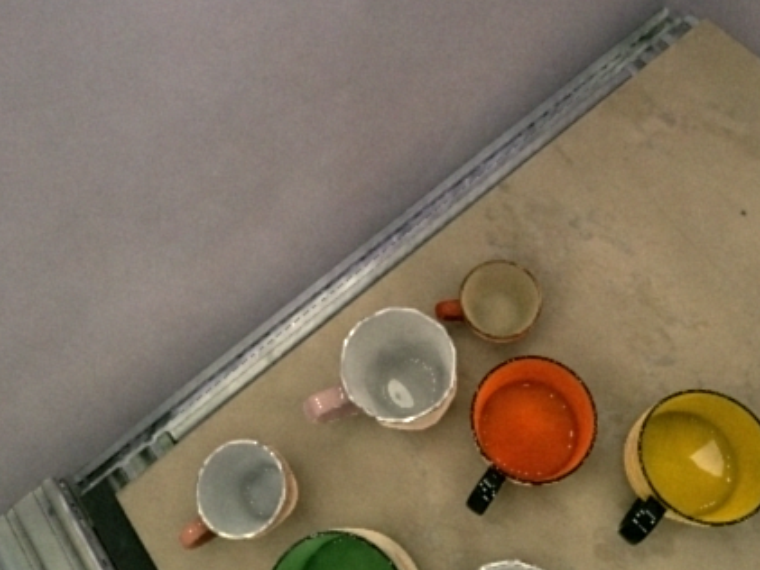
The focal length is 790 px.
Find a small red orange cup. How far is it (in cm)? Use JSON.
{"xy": [490, 303], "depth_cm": 68.4}
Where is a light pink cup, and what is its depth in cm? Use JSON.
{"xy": [380, 379], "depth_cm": 67.2}
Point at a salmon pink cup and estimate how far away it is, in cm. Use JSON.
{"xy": [262, 478], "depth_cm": 66.1}
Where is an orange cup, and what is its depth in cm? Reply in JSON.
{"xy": [549, 410], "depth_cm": 64.2}
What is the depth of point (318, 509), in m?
0.652
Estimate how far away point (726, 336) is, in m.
0.648
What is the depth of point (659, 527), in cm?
60.5
